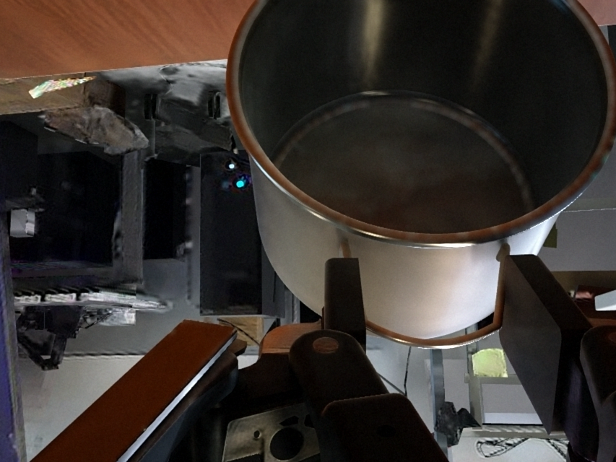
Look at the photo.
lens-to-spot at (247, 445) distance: 117 millimetres
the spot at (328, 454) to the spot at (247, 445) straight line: 21 millimetres
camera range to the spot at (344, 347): 122 millimetres
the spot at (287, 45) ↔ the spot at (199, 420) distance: 133 millimetres
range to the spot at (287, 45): 219 millimetres
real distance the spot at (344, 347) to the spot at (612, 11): 233 millimetres
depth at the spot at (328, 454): 100 millimetres
